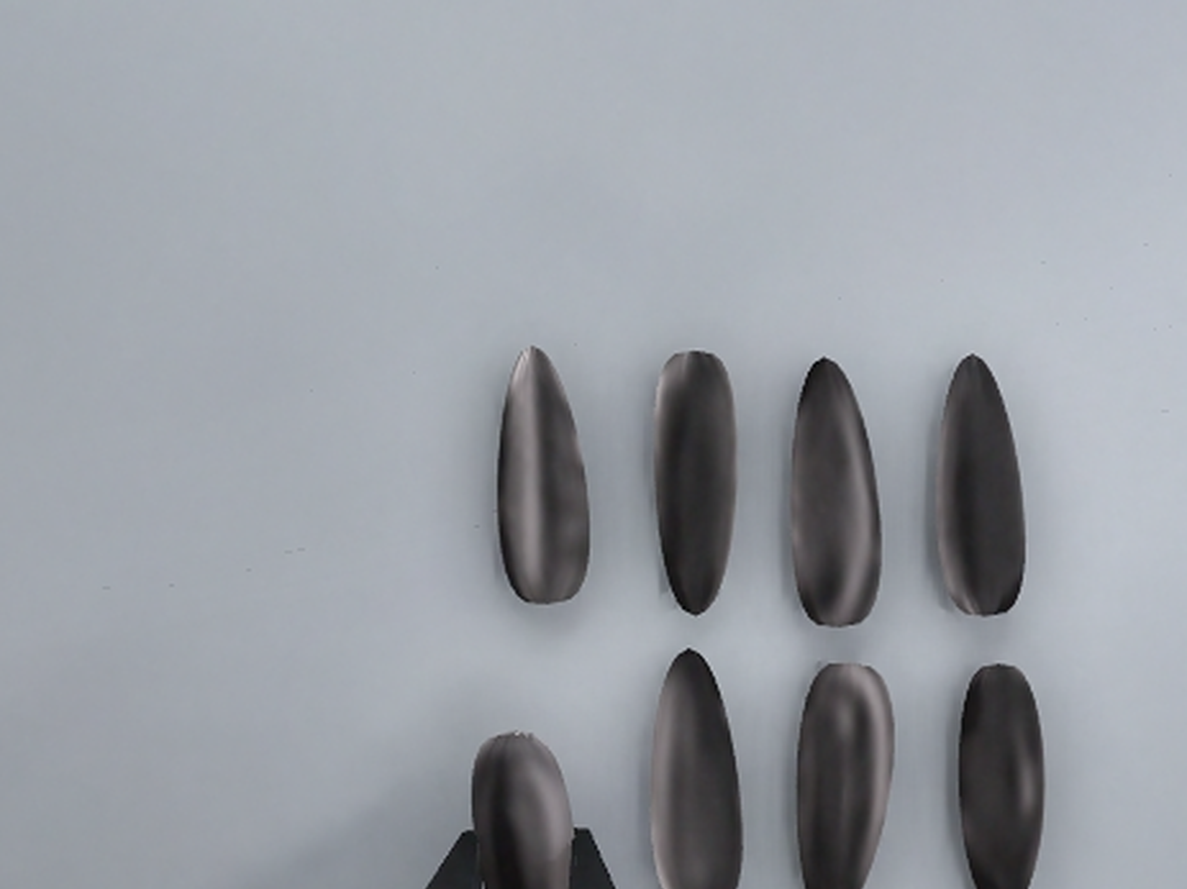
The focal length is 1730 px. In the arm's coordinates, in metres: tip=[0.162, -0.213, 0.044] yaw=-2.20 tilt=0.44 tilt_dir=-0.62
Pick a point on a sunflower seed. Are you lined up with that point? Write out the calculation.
Sunflower seed: at (690, 823)
Spot straight below the gripper: (537, 781)
Offset right in the picture ≈ 0.017 m
Offset up in the picture ≈ -0.004 m
Picture right, in the arm's axes = (cos(yaw), sin(yaw)) = (cos(-2.20), sin(-2.20)) = (-0.589, -0.808)
Picture up, in the arm's axes = (-sin(yaw), cos(yaw)) = (0.808, -0.589)
Move = offset right × picture right + offset up × picture up = 0.017 × (-0.589, -0.808) + (-0.004) × (0.808, -0.589) = (-0.013, -0.011) m
New position = tip + move = (0.162, -0.213) + (-0.013, -0.011) = (0.149, -0.224) m
Length of the move = √((-0.013)² + (-0.011)²) = 0.017 m
Lined up (within 0.02 m)? 0.017 < 0.02, so yes
